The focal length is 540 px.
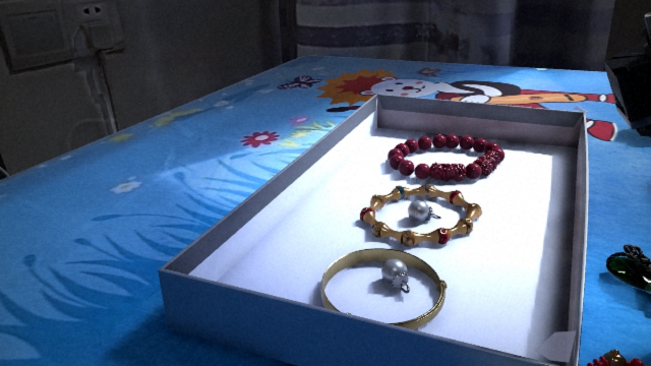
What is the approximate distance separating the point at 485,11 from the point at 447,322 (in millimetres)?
745

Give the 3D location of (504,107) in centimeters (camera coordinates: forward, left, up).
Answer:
(44.9, -14.8, 6.3)

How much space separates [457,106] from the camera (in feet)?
1.526

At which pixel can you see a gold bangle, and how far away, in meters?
(379, 255), 0.299 meters

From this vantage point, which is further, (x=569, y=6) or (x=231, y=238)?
(x=569, y=6)

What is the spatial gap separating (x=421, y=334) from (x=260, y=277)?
0.383 feet

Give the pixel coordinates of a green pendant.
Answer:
(641, 280)

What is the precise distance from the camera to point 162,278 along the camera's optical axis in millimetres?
249

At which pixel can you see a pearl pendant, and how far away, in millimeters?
(418, 210), 334 millimeters

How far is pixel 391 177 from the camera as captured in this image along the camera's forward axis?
403 mm

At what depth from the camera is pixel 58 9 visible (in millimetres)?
797

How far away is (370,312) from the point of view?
262mm

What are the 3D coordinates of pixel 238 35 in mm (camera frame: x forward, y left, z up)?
(1071, 173, 294)

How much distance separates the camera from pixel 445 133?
0.480 metres

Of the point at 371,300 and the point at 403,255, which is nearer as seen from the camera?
the point at 371,300

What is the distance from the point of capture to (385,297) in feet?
0.893

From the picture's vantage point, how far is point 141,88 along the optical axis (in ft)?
3.077

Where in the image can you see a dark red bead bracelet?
[410, 146]

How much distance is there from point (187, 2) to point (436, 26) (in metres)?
0.442

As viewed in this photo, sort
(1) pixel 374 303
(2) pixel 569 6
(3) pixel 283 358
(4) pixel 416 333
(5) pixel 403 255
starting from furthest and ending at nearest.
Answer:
(2) pixel 569 6 → (5) pixel 403 255 → (1) pixel 374 303 → (3) pixel 283 358 → (4) pixel 416 333

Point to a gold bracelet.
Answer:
(379, 203)

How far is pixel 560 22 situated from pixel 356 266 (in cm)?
82.3
